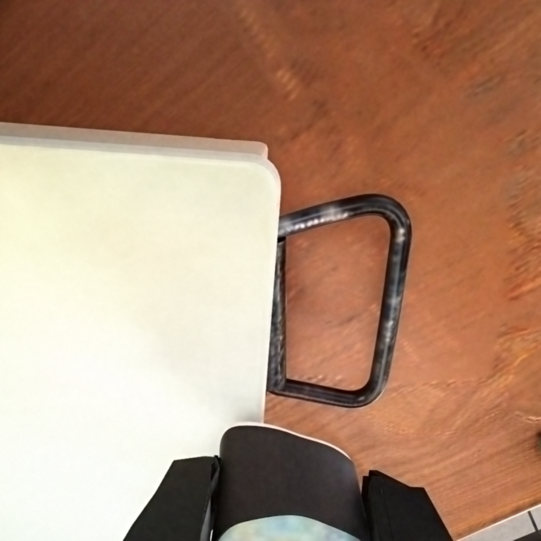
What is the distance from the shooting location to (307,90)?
185 millimetres

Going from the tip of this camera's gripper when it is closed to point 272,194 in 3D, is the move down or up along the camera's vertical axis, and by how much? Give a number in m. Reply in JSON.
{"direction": "up", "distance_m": 0.071}

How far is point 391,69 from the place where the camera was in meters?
0.18

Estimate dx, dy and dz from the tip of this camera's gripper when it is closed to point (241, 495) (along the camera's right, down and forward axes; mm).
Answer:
(-11, -7, -18)

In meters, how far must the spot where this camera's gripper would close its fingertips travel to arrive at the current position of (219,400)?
0.03

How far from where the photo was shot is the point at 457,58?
17.9 centimetres

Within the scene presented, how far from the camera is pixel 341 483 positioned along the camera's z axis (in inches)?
3.90

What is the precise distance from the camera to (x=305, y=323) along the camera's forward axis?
0.23 m

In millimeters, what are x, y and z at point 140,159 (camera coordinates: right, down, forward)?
(-29, -25, 98)

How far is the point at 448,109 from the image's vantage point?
0.19 meters

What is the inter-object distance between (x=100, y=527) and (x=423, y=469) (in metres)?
0.20

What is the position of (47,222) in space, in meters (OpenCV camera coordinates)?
(-0.053, -0.012, 0.104)

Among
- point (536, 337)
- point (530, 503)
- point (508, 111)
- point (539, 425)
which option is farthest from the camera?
point (530, 503)

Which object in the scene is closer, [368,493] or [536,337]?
[368,493]

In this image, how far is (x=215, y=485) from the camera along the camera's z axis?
97 millimetres

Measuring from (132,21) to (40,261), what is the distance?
120 millimetres

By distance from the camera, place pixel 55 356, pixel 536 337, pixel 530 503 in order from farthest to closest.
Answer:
pixel 530 503 → pixel 536 337 → pixel 55 356

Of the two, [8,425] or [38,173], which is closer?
[38,173]

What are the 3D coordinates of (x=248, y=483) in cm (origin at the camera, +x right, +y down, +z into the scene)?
(-0.5, 4.5, 9.2)

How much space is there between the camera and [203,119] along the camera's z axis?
191mm

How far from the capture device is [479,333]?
22.9 centimetres

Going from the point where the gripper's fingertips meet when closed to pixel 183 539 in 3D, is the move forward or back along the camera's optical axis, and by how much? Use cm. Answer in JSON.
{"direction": "back", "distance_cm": 2.8}

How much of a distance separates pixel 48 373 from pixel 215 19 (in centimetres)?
14.6

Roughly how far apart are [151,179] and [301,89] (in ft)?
0.36

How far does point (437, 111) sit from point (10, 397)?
0.623 feet

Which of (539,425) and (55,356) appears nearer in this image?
(55,356)

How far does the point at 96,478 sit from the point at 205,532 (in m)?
0.07
